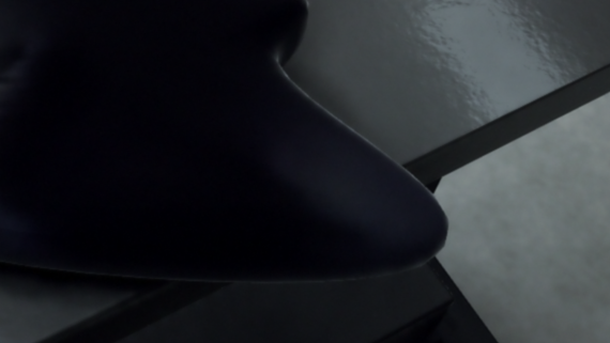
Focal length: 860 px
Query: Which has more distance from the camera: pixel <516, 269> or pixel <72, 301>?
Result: pixel <516, 269>
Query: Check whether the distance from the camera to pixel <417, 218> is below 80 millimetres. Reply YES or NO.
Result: NO
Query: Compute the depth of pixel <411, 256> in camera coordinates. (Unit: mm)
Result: 174 millimetres
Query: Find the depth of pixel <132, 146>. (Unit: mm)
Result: 166 millimetres
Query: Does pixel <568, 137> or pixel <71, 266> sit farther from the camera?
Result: pixel <568, 137>
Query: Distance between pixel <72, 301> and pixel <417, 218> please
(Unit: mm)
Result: 73 millimetres
